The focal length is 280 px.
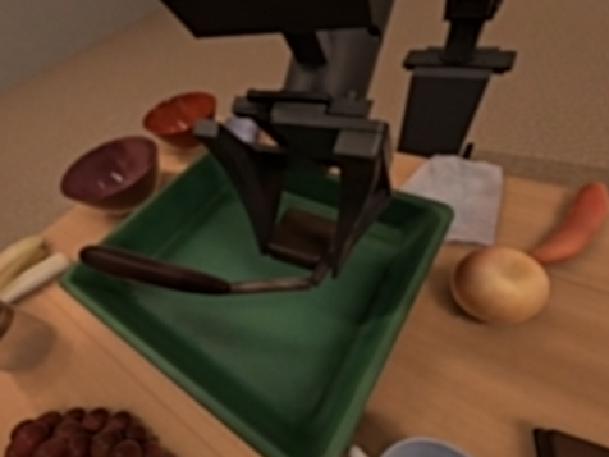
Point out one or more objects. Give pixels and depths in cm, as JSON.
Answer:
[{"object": "red bowl", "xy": [175, 110], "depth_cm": 56.2}, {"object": "apple", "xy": [500, 286], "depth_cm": 24.3}, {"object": "purple bowl", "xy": [90, 178], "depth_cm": 43.8}, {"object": "dark red grapes", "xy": [28, 455], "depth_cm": 18.5}]

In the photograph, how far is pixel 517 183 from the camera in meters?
0.396

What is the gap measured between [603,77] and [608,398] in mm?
1691

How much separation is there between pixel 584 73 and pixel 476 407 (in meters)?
1.771

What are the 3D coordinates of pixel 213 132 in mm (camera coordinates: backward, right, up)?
(-164, -56, 55)

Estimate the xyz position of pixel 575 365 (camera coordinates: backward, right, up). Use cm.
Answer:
(-25.2, 22.6, -11.9)

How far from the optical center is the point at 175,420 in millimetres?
236

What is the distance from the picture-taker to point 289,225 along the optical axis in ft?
0.817

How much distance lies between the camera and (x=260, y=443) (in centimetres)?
17.4

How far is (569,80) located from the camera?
1392mm

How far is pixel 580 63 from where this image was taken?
1.471 meters

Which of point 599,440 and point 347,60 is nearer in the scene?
point 347,60

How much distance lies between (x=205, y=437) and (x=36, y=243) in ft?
1.299

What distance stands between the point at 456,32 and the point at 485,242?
460 mm

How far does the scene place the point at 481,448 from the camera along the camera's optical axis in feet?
0.709

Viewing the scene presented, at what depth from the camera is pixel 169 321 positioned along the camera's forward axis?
299 mm

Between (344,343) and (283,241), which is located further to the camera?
(344,343)

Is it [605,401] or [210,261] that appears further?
[210,261]
